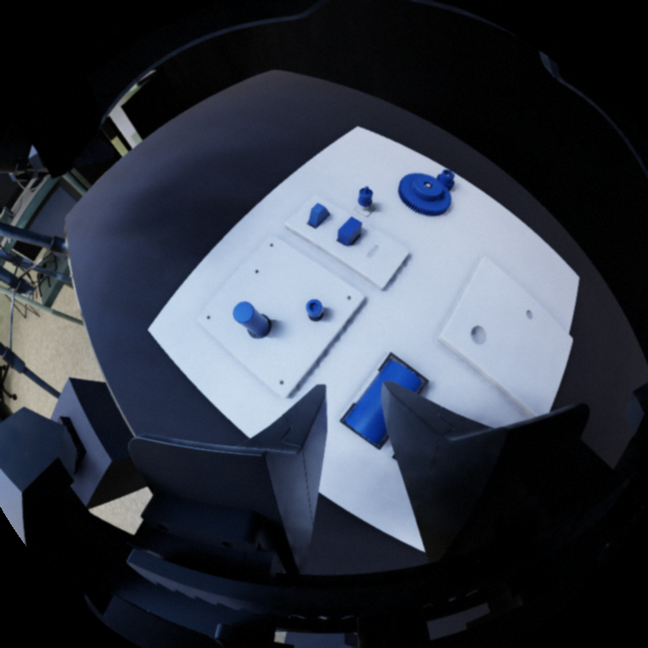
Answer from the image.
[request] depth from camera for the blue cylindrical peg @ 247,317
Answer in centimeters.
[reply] That's 17.3cm.
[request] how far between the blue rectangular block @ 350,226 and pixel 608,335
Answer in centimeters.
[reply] Roughly 40.5cm in a straight line.
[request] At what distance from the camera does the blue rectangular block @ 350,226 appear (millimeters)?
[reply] Somewhere near 217mm.
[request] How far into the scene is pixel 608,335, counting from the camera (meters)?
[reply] The depth is 0.205m.
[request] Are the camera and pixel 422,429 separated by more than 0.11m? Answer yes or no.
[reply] no
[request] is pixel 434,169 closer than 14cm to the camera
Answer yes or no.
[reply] no
